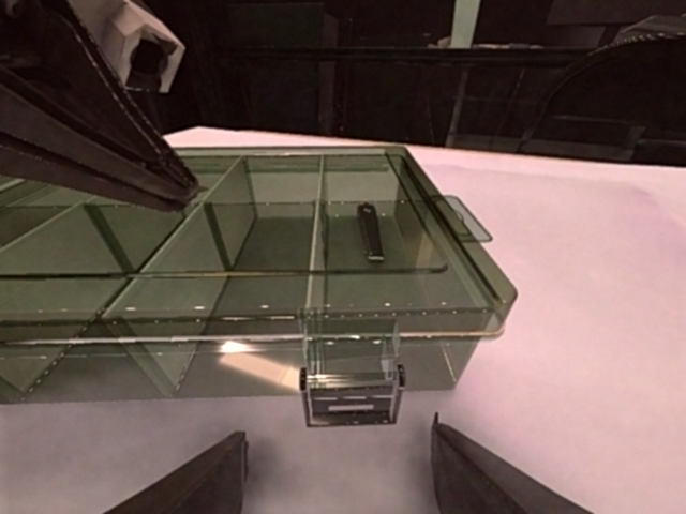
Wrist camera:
Prompt: Give me the depth of the surface at (235, 458). (in centimetres) Leave out the unit.
Response: 6.1

Prompt: Give me the depth of the surface at (166, 11). (in centimetres) Leave out the unit.
Response: 112.5

Prompt: Give me the depth of the surface at (79, 116). (in centimetres) Leave out the unit.
Response: 10.1

Prompt: Give me the depth of the surface at (308, 41). (in centimetres) Leave out the unit.
Response: 119.0

Prompt: Give me the depth of the surface at (615, 120). (in centimetres) Leave out the unit.
Response: 68.4

Prompt: Give me the depth of the surface at (489, 116). (in centimetres) Leave out the unit.
Response: 162.3

Prompt: Please report the distance between the lens and the surface at (228, 70). (in centimetres) Leave out the unit.
Response: 136.0

Prompt: How much distance lies between the surface at (308, 41) and the surface at (79, 116), point to point? (in centimetres) Leave out the unit.
Response: 139.7

